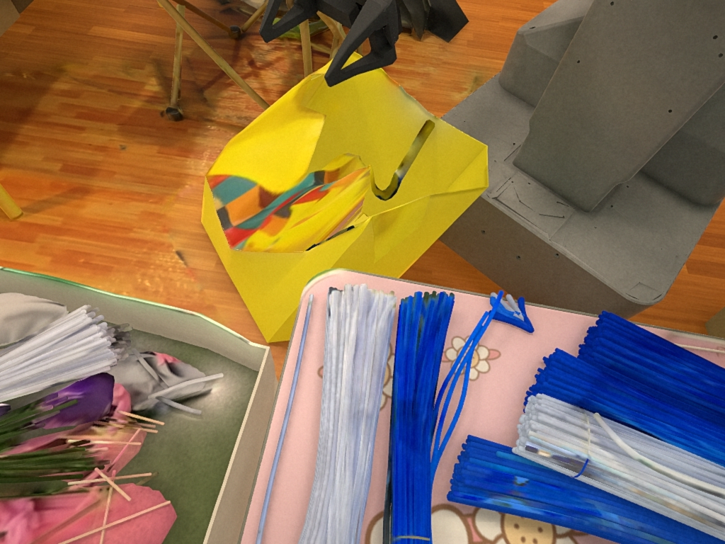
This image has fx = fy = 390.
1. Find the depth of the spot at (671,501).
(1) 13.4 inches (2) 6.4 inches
1
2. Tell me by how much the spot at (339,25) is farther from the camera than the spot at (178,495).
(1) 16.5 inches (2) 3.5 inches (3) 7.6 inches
1
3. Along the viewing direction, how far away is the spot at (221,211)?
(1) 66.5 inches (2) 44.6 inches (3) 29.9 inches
3
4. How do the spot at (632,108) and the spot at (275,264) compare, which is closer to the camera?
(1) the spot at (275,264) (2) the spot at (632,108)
2
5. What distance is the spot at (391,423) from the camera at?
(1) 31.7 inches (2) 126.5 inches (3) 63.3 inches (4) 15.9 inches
4
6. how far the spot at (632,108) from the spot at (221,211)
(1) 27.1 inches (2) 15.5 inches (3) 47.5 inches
1
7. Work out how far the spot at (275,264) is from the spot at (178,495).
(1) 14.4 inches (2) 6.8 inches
1
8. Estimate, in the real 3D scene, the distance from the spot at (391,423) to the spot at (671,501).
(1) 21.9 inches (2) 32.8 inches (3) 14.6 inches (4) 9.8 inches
4
